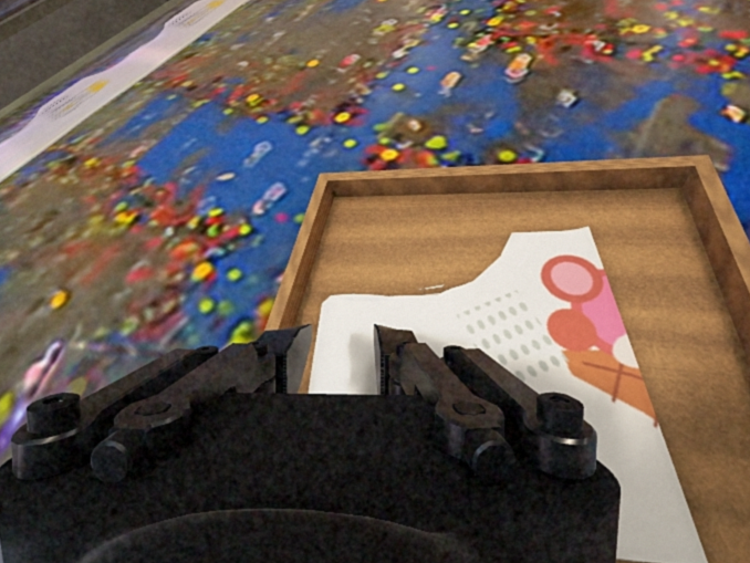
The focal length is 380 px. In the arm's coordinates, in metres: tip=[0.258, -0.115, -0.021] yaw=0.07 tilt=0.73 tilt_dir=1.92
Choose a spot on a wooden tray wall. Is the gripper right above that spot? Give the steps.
Wooden tray wall: pixel (352, 183)
Where the gripper would land: (358, 355)
Error right in the picture ≈ -0.004 m
Error up in the picture ≈ 0.122 m
Picture right, in the arm's axes = (cos(yaw), sin(yaw)) = (cos(0.07), sin(0.07)) = (0.998, 0.070)
Picture up, in the arm's axes = (-sin(yaw), cos(yaw)) = (-0.070, 0.998)
Move = error right · picture right + error up · picture up = -0.004 · (0.998, 0.070) + 0.122 · (-0.070, 0.998) = (-0.013, 0.121) m
Goal = tip + move = (0.258, -0.115) + (-0.013, 0.121) = (0.245, 0.006) m
Length of the move = √((-0.013)² + 0.121²) = 0.122 m
Lined up (within 0.02 m)? 0.122 ≥ 0.02, so no
